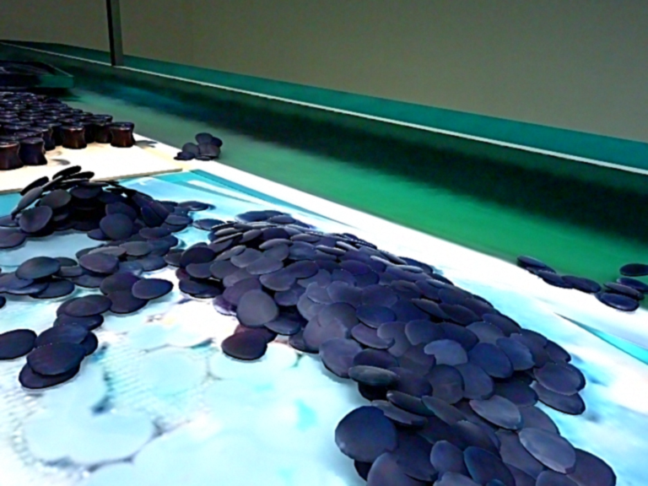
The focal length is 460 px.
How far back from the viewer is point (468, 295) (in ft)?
0.808

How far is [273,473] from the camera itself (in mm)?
142

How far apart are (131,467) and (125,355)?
2.25 inches

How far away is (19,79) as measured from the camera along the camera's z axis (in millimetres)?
740

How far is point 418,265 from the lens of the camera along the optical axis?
28.8cm

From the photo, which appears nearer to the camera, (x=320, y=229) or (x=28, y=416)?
(x=28, y=416)

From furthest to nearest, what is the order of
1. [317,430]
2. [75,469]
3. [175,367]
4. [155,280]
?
[155,280] → [175,367] → [317,430] → [75,469]

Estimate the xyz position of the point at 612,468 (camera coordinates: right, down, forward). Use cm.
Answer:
(9.8, 7.7, 15.5)

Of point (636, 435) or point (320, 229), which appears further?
point (320, 229)

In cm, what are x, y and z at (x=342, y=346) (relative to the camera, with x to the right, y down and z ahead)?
(0.8, 4.3, 19.2)

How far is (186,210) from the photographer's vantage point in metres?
0.341

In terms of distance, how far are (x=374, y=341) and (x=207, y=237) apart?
148 mm

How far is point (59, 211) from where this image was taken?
0.948 ft

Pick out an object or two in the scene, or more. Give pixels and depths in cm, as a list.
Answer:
- dark oval disc (353, 266): 24.4 cm
- dark oval discs (623, 295): 27.8 cm

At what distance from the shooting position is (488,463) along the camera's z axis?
0.469 ft

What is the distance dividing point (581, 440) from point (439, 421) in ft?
0.190

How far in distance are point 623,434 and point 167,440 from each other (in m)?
0.166

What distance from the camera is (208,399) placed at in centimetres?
16.9
